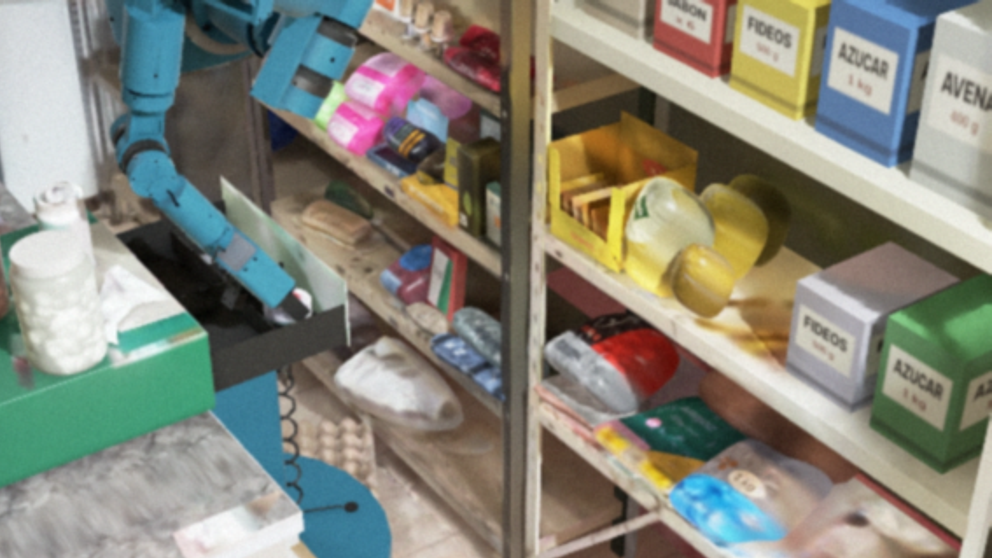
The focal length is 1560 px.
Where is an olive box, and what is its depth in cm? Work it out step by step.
Pixel: (473, 174)
Edge pixels: (478, 139), (478, 236)
Size in pixels = 236 - 139 = 97 px
Real size ~ 17.5 cm
Depth = focal length * real size / size in pixels = 1560 * 17.5 / 97 = 281.4 cm
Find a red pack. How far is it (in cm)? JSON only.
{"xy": [455, 58], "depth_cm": 264.4}
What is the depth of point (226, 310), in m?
2.120
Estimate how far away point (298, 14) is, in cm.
189.3
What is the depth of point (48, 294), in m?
1.764
